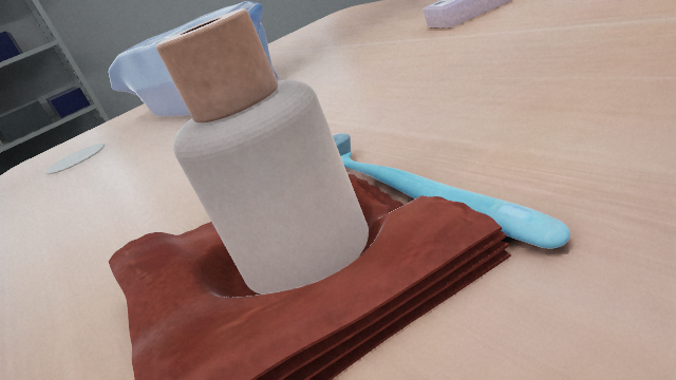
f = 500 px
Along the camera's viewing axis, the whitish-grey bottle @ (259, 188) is 18cm out.
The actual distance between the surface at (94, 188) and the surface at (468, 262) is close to 42cm.
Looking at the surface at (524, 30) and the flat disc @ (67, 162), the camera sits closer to the surface at (524, 30).
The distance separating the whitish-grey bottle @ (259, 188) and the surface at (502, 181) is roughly 12cm.
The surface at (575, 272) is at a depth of 17cm.
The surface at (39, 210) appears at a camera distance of 49cm.
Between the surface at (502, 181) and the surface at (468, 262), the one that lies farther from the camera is the surface at (502, 181).
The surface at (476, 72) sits 39cm from the camera.
